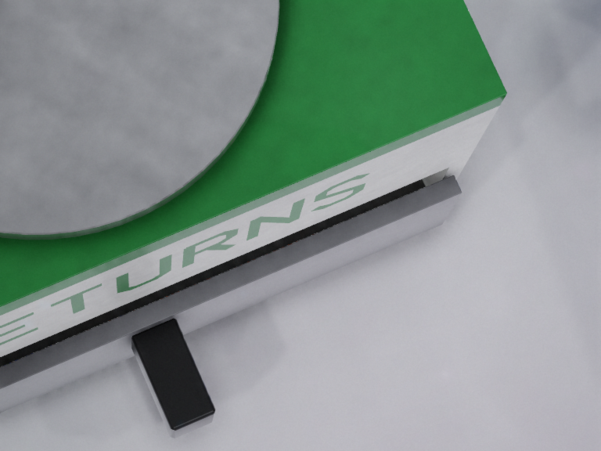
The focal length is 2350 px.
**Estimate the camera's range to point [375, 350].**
About 24.2 inches.

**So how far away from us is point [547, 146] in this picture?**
It's about 24.7 inches away.

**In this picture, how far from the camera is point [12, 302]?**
Maybe 19.5 inches.

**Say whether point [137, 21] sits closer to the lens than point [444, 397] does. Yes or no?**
Yes.

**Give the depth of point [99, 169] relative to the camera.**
I'd estimate 19.5 inches.

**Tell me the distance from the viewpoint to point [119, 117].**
It's roughly 19.6 inches from the lens.

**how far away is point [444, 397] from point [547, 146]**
roughly 2.9 inches

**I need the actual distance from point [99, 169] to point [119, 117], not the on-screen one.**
They're about 0.5 inches apart.

